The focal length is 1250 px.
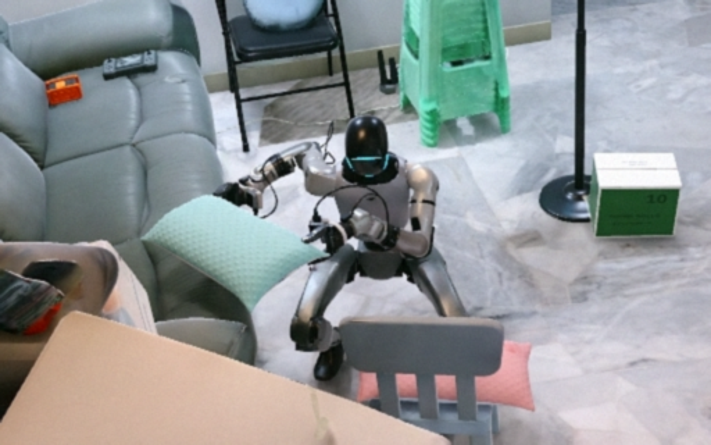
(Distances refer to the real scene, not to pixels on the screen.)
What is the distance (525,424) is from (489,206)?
42.68 inches

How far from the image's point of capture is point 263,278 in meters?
3.016

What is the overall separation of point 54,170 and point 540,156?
1.743 meters

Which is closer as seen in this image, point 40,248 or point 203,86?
point 40,248

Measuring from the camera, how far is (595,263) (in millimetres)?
4024

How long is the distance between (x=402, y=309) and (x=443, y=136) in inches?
41.38

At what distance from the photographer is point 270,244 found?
10.104 feet

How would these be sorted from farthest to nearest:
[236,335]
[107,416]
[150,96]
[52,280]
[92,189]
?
[150,96], [92,189], [236,335], [52,280], [107,416]

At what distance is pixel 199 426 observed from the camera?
2.062m

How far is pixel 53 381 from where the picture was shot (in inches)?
82.25

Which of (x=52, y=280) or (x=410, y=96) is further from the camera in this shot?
(x=410, y=96)

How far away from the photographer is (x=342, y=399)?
2.188 meters

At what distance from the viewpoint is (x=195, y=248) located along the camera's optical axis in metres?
3.132

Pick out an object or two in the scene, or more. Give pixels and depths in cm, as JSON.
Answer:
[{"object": "fan", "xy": [572, 205], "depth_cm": 426.0}, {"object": "dark grey block", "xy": [114, 70], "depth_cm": 438.6}, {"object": "blue chair", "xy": [400, 353], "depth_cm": 290.3}, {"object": "carton", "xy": [636, 185], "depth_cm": 401.1}, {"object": "orange gadget", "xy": [54, 93], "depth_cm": 426.5}, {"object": "green stools", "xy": [468, 61], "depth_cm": 454.9}]

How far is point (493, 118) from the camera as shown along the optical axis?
15.860 feet

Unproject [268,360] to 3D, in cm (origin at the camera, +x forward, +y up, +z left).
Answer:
(374.7, -41.3, 25.9)

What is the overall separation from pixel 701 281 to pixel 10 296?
2.369m

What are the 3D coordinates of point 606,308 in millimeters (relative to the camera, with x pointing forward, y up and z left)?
(3834, -261, -766)
